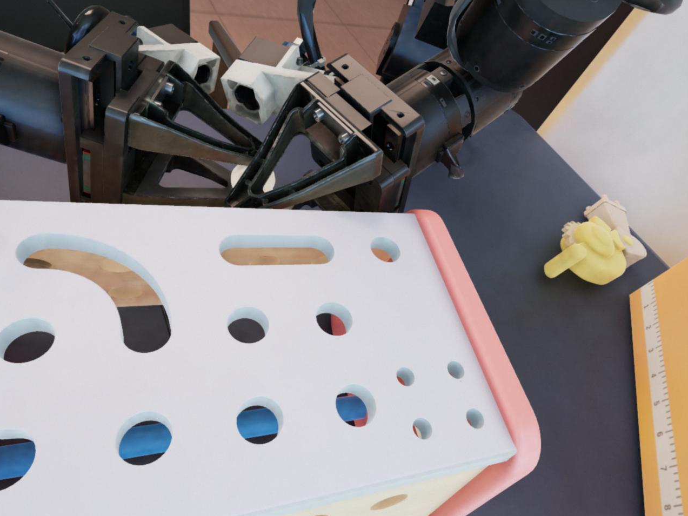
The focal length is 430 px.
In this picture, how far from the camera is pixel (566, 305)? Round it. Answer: Relative to the camera, pixel (566, 305) sits at a depth of 46 cm.
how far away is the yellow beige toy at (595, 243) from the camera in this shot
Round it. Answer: From the lens, the yellow beige toy at (595, 243) is about 46 cm away.
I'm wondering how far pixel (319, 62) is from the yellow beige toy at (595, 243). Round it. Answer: The distance of the yellow beige toy at (595, 243) from pixel (319, 62) is about 35 cm.
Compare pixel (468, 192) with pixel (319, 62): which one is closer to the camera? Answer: Comparing pixel (468, 192) with pixel (319, 62), the nearer to the camera is pixel (319, 62).
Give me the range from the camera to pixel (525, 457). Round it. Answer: Pixel (525, 457) sits 16 cm from the camera.
